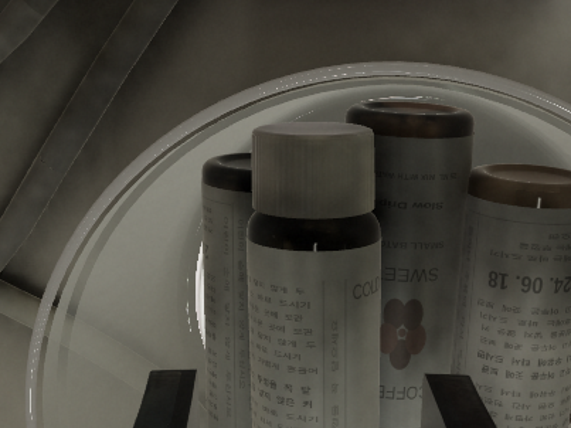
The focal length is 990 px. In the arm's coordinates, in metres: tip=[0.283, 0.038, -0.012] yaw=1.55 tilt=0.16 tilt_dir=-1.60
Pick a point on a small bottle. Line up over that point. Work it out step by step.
Small bottle: pixel (339, 306)
Going straight down, the gripper lands at: (314, 399)
Offset right in the picture ≈ 0.004 m
Offset up in the picture ≈ 0.017 m
Picture right, in the arm's axes = (cos(yaw), sin(yaw)) = (cos(1.55), sin(1.55)) = (0.021, 1.000)
Picture up, in the arm's axes = (-sin(yaw), cos(yaw)) = (-1.000, 0.021)
Move = offset right * picture right + offset up * picture up = 0.004 * (0.021, 1.000) + 0.017 * (-1.000, 0.021) = (-0.017, 0.004) m
New position = tip + move = (0.283, 0.038) + (-0.017, 0.004) = (0.266, 0.042) m
Length of the move = sqrt((-0.017)^2 + 0.004^2) = 0.017 m
Lined up before the move (within 0.02 m)? 0.017 < 0.02, so yes
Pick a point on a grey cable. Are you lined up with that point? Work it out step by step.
Grey cable: pixel (78, 116)
Going straight down, the gripper lands at: (314, 399)
Offset right in the picture ≈ -0.056 m
Offset up in the picture ≈ 0.041 m
Picture right, in the arm's axes = (cos(yaw), sin(yaw)) = (cos(1.55), sin(1.55)) = (0.021, 1.000)
Picture up, in the arm's axes = (-sin(yaw), cos(yaw)) = (-1.000, 0.021)
Move = offset right * picture right + offset up * picture up = -0.056 * (0.021, 1.000) + 0.041 * (-1.000, 0.021) = (-0.042, -0.055) m
New position = tip + move = (0.283, 0.038) + (-0.042, -0.055) = (0.241, -0.017) m
Length of the move = sqrt((-0.042)^2 + (-0.055)^2) = 0.069 m
Lined up (within 0.02 m)? 0.069 >= 0.02, so no
